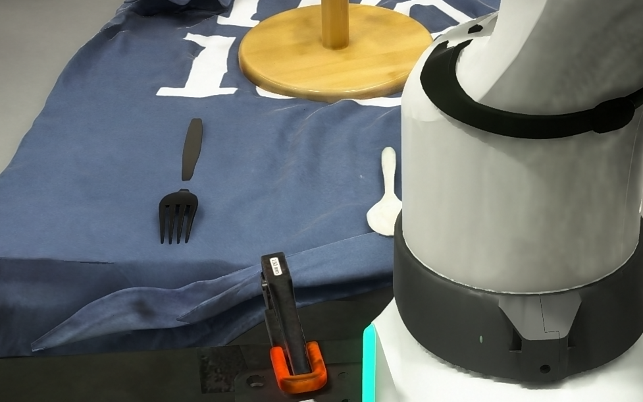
**From where this photo was taken, how far away is the wooden mug tree seen at (299, 47)? (in centimeters)**
roughly 154cm

**Could you work out the distance between the white plastic spoon seen at (389, 211) and the wooden mug tree seen at (299, 47)? (in centimeters)**
roughly 27cm

**Tell me if the black plastic fork seen at (180, 198) is nearer to the camera than 50cm.**
no

